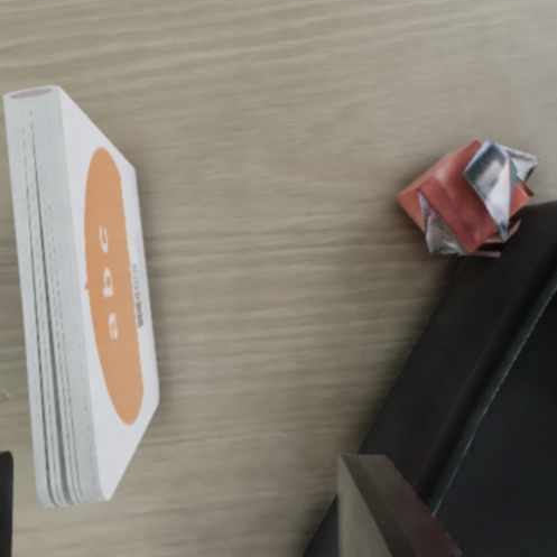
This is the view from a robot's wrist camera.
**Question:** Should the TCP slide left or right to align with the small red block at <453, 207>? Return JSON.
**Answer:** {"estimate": "right"}

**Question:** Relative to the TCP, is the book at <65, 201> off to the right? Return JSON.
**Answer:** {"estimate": false}

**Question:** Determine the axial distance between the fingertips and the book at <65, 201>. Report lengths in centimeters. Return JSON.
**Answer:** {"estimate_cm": 3.5}

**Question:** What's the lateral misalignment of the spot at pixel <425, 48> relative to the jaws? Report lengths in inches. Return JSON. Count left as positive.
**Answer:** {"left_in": -3.4}

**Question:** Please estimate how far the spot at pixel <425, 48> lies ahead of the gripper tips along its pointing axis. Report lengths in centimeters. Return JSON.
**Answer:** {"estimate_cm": 13.9}

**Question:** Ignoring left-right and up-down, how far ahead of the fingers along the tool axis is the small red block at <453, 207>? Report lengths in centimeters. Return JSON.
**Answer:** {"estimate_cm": 10.9}

